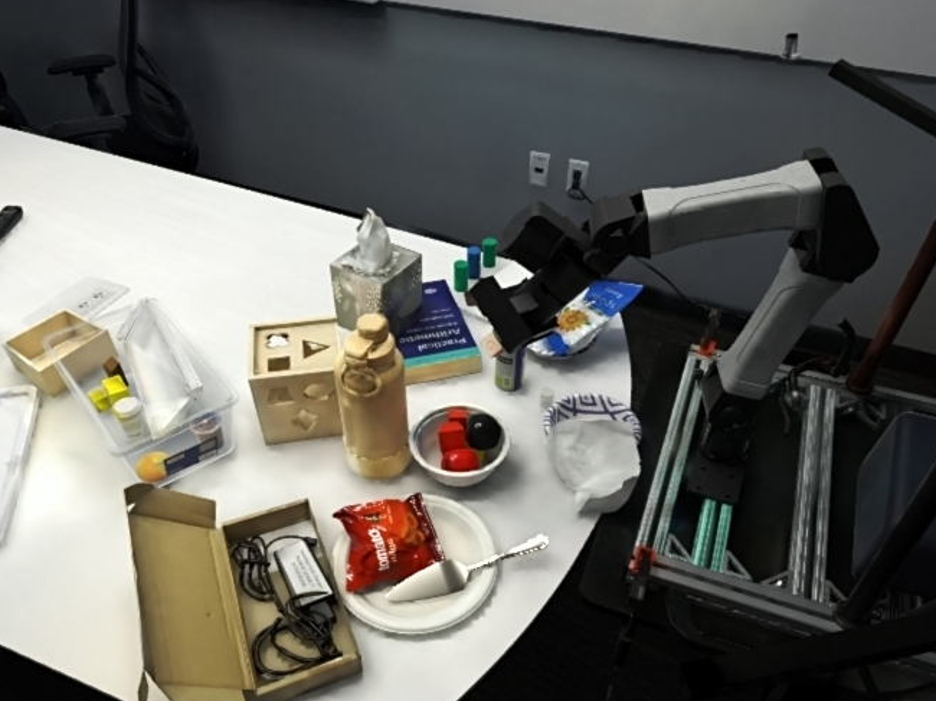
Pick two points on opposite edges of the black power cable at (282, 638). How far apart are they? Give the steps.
True size ≈ 10.8 cm
Opposite edges: (252, 650), (336, 618)
Size in pixels = √((336 − 252)² + (650 − 618)²) = 90 px
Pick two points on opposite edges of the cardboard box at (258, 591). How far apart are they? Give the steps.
True size ≈ 25.2 cm
Opposite edges: (136, 601), (338, 586)
Size in pixels = √((338 − 136)² + (601 − 586)²) = 203 px
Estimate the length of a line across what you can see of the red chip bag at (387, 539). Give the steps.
True size ≈ 12.0 cm
Opposite edges: (350, 548), (434, 529)
Size in pixels = √((434 − 350)² + (548 − 529)²) = 86 px
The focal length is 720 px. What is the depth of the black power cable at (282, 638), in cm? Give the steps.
Depth = focal length × true size ÷ size in pixels = 720 × 10.8 ÷ 90 = 86.4 cm
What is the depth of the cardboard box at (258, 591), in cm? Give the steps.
Depth = focal length × true size ÷ size in pixels = 720 × 25.2 ÷ 203 = 89.4 cm
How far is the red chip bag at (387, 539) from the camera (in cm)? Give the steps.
Depth = focal length × true size ÷ size in pixels = 720 × 12.0 ÷ 86 = 100.5 cm
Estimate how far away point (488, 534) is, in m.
1.005
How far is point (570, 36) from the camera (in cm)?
223.4
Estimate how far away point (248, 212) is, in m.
1.685
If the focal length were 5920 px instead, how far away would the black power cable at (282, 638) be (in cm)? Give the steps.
Depth = focal length × true size ÷ size in pixels = 5920 × 10.8 ÷ 90 = 710.4 cm
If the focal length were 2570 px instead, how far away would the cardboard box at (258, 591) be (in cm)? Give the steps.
Depth = focal length × true size ÷ size in pixels = 2570 × 25.2 ÷ 203 = 319.0 cm
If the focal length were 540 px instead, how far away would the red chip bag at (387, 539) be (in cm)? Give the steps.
Depth = focal length × true size ÷ size in pixels = 540 × 12.0 ÷ 86 = 75.3 cm
